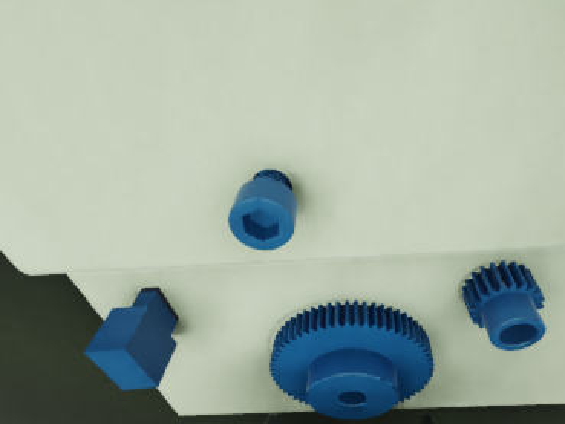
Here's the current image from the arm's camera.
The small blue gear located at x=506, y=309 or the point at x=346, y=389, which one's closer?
small blue gear located at x=506, y=309
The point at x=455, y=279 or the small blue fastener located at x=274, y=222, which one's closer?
small blue fastener located at x=274, y=222
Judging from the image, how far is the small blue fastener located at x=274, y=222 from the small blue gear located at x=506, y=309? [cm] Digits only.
7.1
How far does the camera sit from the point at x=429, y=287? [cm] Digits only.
11.4
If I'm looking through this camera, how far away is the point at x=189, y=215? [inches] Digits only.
3.7
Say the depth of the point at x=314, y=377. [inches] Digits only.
4.8
